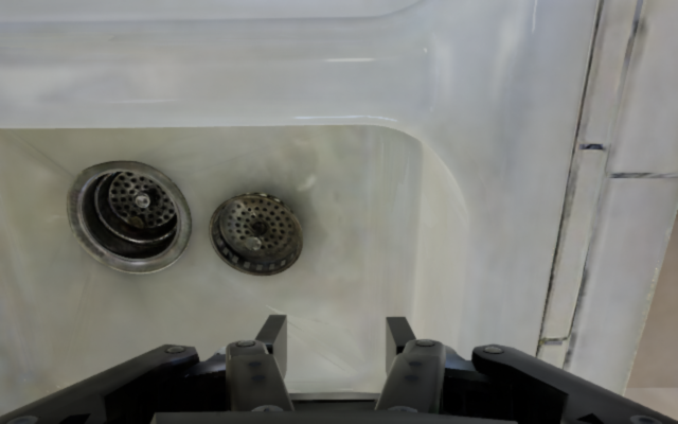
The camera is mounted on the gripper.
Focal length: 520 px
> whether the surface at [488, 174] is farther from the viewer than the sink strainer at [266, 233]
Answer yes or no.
No
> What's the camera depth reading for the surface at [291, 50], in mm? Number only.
249
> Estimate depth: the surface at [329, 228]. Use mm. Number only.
481
